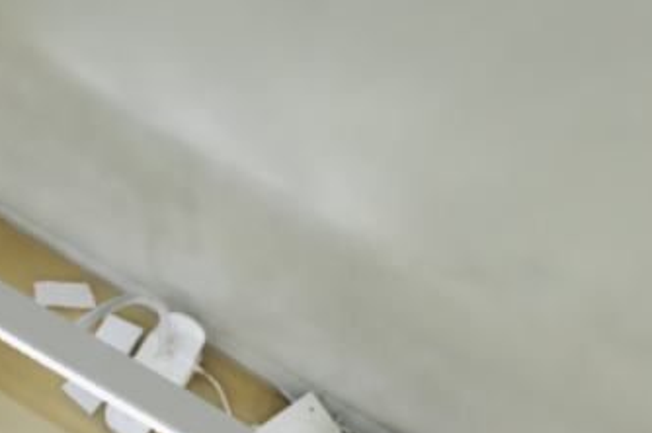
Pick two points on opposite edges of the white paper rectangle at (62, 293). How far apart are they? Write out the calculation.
Real span ≈ 5.5 cm
Endpoints: (35, 292), (91, 295)
Span in pixels = sqrt((91 - 35)^2 + (295 - 292)^2) = 56 px
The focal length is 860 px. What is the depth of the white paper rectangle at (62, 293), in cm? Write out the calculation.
Distance = focal length * real span / span in pixels = 860 * 5.5 / 56 = 84.5 cm
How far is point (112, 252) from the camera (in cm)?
83.7
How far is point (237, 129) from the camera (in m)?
0.596
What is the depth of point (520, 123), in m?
0.469
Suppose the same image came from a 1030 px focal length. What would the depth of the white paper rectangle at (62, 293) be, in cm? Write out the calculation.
Distance = focal length * real span / span in pixels = 1030 * 5.5 / 56 = 101.2 cm
